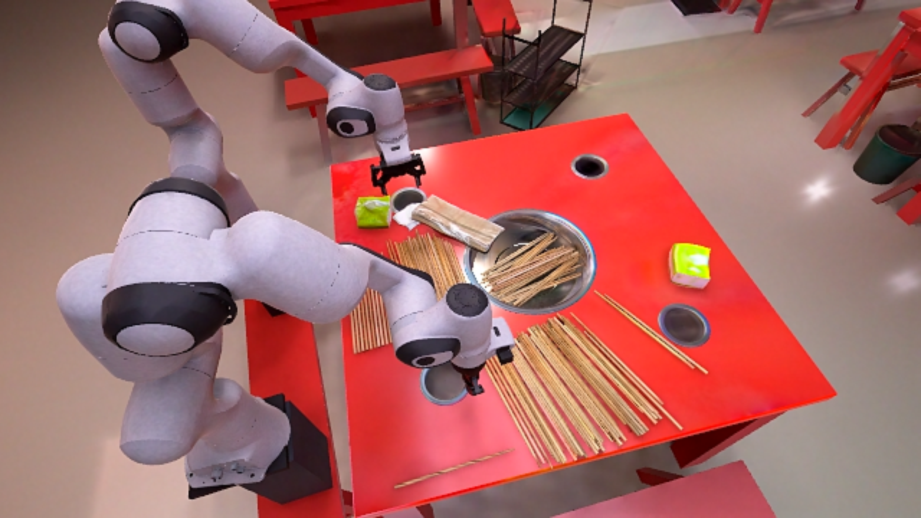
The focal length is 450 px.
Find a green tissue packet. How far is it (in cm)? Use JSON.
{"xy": [370, 217], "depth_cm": 135.2}
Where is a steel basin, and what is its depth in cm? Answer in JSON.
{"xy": [520, 233], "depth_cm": 141.1}
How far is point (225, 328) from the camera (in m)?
2.033
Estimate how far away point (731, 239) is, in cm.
220.6
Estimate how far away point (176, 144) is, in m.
1.033
